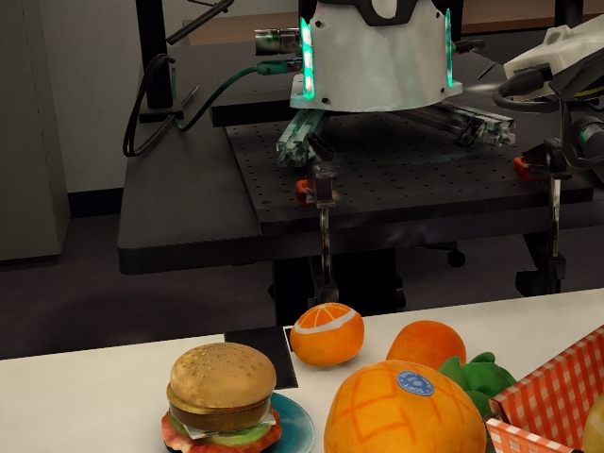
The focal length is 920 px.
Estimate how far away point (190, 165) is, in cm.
102.5
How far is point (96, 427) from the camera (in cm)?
63.9
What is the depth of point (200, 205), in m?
0.886
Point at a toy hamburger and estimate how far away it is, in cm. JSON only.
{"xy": [232, 388], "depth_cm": 56.1}
